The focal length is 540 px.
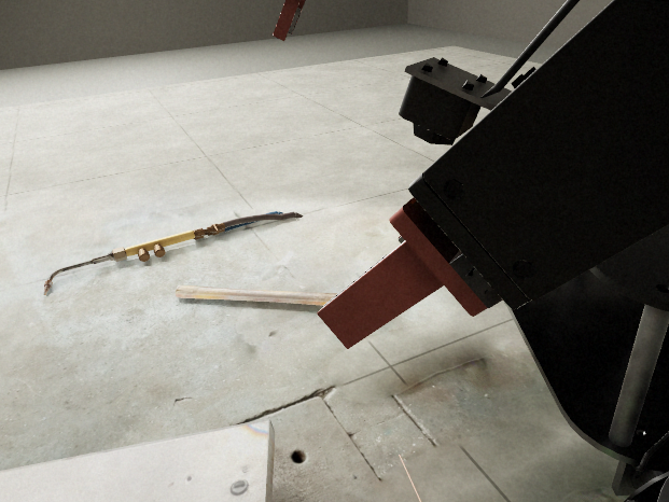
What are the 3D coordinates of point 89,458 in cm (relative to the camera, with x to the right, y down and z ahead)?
(-29.5, 25.1, 65.3)

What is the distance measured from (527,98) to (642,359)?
1.381ft

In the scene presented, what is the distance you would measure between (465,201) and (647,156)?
1.60 inches

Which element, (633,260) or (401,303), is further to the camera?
(633,260)

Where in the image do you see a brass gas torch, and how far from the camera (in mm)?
(115,255), 1150 mm

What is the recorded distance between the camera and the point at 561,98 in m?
0.114

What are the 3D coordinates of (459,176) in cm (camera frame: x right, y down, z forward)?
(3.1, -1.9, 13.3)

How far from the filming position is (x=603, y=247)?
0.401 feet

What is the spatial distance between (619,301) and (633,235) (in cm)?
66.7

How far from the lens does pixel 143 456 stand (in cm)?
63.8

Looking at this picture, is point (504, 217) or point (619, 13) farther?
point (504, 217)

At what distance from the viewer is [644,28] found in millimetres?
102

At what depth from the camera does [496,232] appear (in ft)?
0.439

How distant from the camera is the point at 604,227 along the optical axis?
12.0cm

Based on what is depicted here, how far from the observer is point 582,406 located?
0.550 metres

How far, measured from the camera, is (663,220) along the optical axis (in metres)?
0.114

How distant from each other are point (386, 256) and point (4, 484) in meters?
0.674

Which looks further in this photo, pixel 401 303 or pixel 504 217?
pixel 401 303
